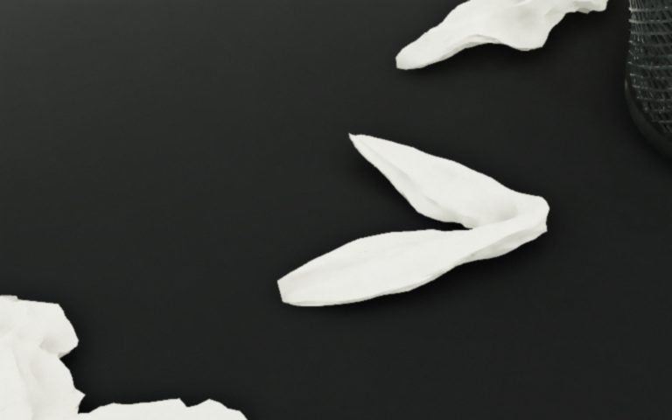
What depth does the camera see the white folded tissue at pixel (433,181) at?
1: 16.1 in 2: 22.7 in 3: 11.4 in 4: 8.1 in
3
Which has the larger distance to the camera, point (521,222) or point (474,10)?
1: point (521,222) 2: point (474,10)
2
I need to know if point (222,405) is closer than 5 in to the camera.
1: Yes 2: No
2
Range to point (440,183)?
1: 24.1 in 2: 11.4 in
2
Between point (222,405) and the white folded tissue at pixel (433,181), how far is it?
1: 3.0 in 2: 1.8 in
1
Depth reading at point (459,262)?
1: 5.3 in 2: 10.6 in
2
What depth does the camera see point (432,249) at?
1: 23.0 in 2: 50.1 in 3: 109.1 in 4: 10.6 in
4
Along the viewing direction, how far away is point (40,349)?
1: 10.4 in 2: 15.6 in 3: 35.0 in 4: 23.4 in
1
